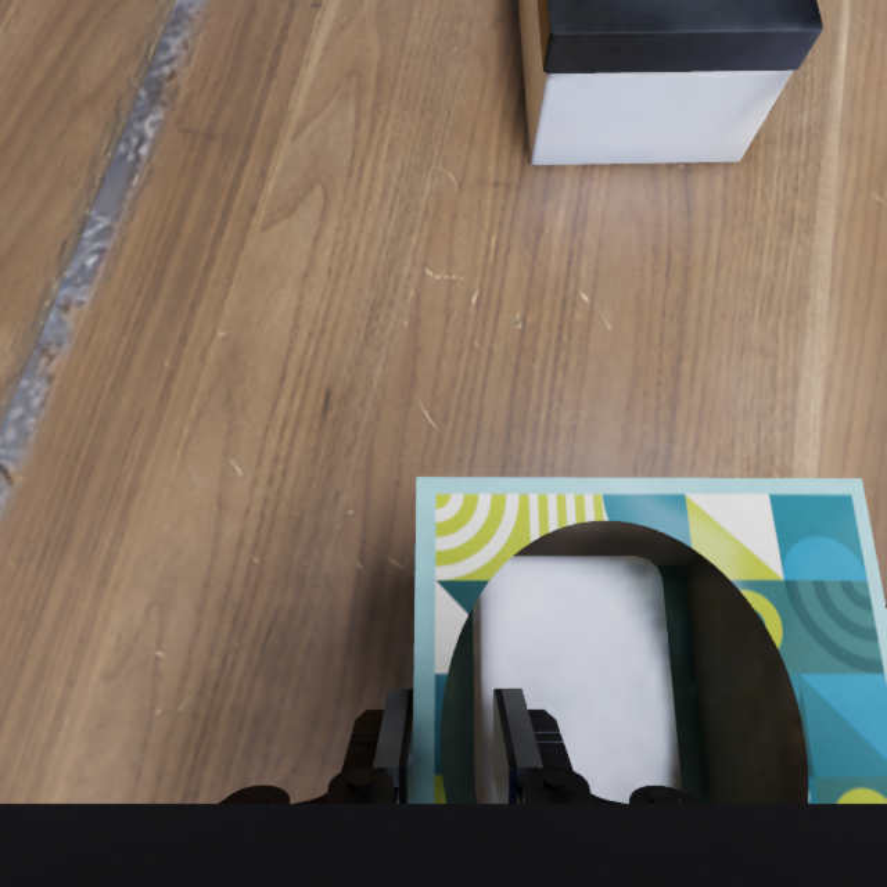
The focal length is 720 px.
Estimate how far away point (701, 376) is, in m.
0.335
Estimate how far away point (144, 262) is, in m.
0.351
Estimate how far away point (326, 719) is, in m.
0.288
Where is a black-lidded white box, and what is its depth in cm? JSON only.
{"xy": [577, 124], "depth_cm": 34.2}
